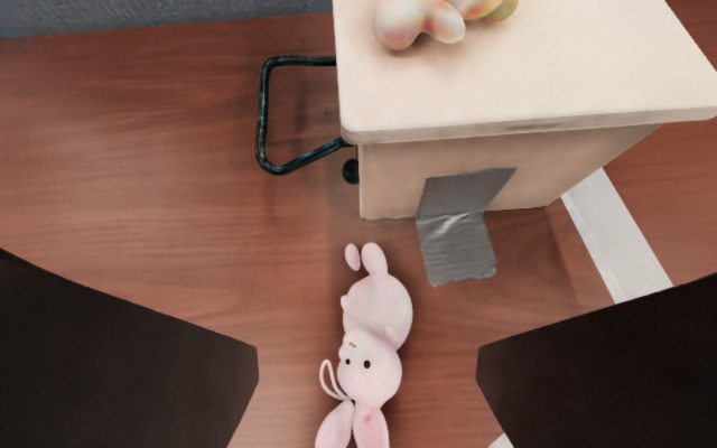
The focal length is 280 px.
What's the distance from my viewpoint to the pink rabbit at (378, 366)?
14.5 cm.

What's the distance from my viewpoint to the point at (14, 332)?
2.7 cm.

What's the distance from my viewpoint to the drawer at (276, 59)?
20.9 cm.

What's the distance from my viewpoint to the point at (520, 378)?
6.3 cm.

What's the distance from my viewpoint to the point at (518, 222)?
20.4 cm.

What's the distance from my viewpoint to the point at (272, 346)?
17.6 cm.

